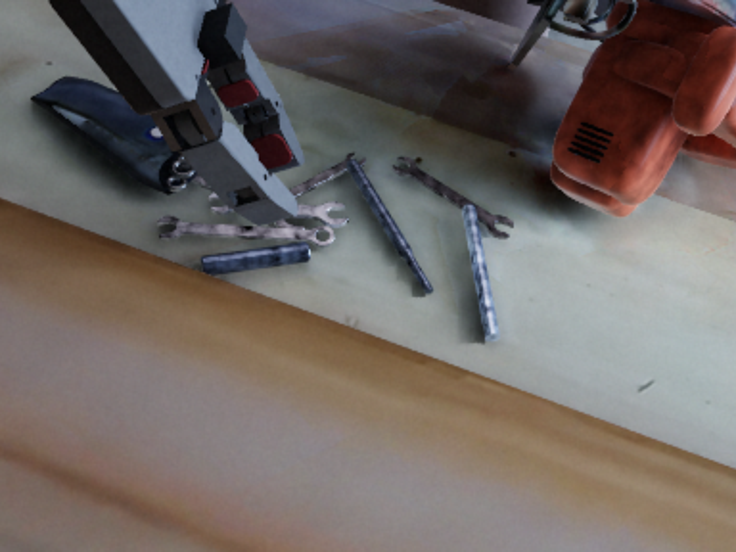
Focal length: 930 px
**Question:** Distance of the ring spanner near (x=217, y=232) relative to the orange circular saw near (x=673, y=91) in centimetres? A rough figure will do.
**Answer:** 39 centimetres

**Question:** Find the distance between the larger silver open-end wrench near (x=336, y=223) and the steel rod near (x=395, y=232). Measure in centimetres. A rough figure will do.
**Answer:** 5 centimetres

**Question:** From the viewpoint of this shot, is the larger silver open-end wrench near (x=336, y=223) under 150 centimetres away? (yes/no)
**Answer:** Yes

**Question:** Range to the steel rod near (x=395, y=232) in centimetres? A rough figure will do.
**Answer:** 81 centimetres

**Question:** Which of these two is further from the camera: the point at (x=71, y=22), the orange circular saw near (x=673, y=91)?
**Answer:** The orange circular saw near (x=673, y=91)

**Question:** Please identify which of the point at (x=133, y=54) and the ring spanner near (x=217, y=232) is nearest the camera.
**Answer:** The point at (x=133, y=54)

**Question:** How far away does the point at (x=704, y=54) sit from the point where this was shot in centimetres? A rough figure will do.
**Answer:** 70 centimetres

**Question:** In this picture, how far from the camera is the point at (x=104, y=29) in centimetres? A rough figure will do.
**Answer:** 58 centimetres

